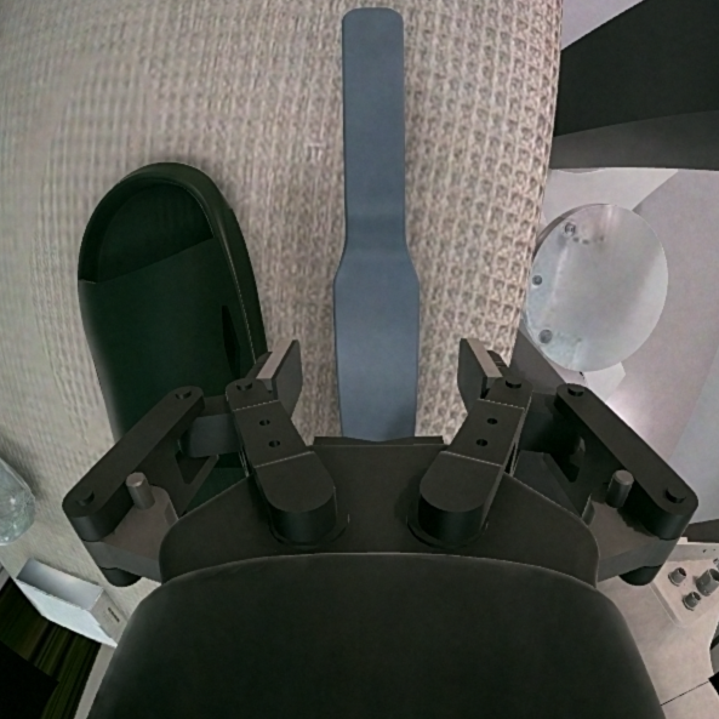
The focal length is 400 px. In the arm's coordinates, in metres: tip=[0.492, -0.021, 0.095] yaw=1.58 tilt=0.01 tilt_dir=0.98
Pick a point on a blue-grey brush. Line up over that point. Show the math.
Blue-grey brush: pixel (372, 403)
Spot straight below the gripper: (379, 342)
Error right in the picture ~ -0.003 m
Error up in the picture ~ -0.031 m
Picture right, in the arm's axes = (cos(yaw), sin(yaw)) = (cos(1.58), sin(1.58)) = (-0.009, 1.000)
Picture up, in the arm's axes = (-sin(yaw), cos(yaw)) = (-1.000, -0.009)
Move = error right * picture right + error up * picture up = -0.003 * (-0.009, 1.000) + (-0.031) * (-1.000, -0.009) = (0.031, -0.003) m
Target = tip + move = (0.492, -0.021) + (0.031, -0.003) = (0.523, -0.024) m
Distance to move = sqrt(0.031**2 + (-0.003)**2) = 0.031 m
Lined up before the move (within 0.02 m)? 0.031 >= 0.02, so no
